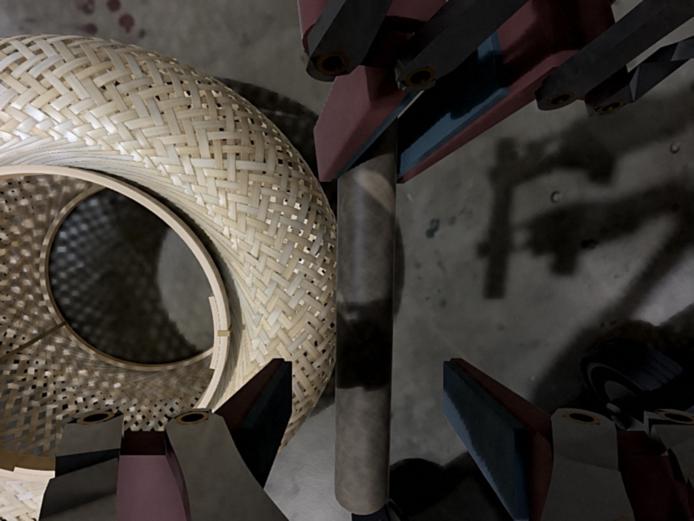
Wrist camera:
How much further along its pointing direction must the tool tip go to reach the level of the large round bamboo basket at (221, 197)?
Depth-wise, along the approach, the large round bamboo basket lies in front of the fingers by 13.1 cm.
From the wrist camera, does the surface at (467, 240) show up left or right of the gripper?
To line up with the surface at (467, 240), the gripper must shift right.
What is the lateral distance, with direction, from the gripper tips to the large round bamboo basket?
Relative to the jaws, the side-to-side position of the large round bamboo basket is 10.0 cm to the left.
